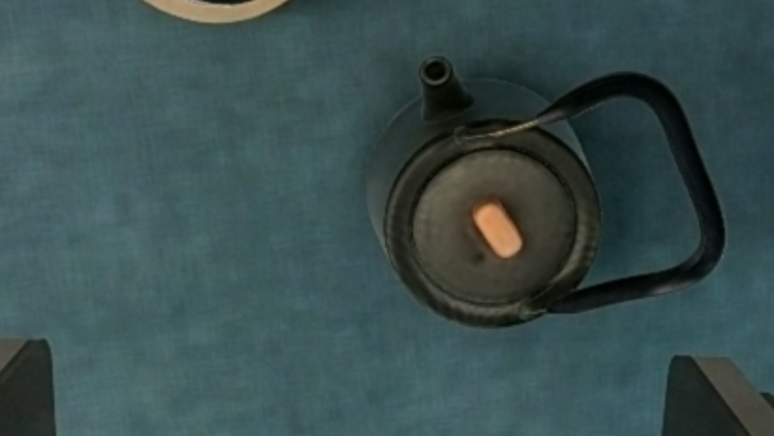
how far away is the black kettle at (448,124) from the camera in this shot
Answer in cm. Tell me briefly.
I'd say 38.1 centimetres.
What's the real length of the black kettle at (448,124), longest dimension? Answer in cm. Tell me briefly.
Around 13.2 centimetres, longest side.
